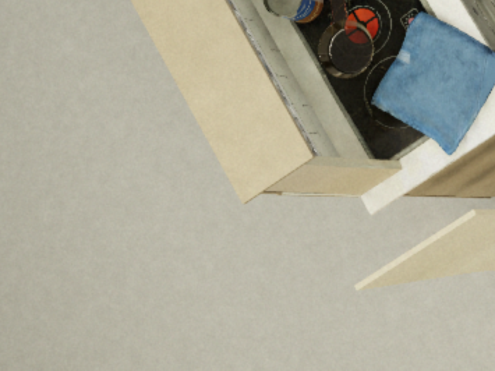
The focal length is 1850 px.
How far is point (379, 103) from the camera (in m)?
2.693
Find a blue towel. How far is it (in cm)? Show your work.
Pixel: (437, 99)
Endpoints: (410, 126), (465, 32)
Size in pixels = √((465 − 410)² + (126 − 32)²) = 109 px
Physical size ≈ 15.9 cm
Depth = focal length × physical size ÷ size in pixels = 1850 × 15.9 ÷ 109 = 269.9 cm
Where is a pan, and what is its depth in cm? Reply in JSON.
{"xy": [343, 43], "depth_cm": 273.5}
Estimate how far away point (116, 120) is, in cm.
361.8
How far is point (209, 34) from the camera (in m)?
2.337
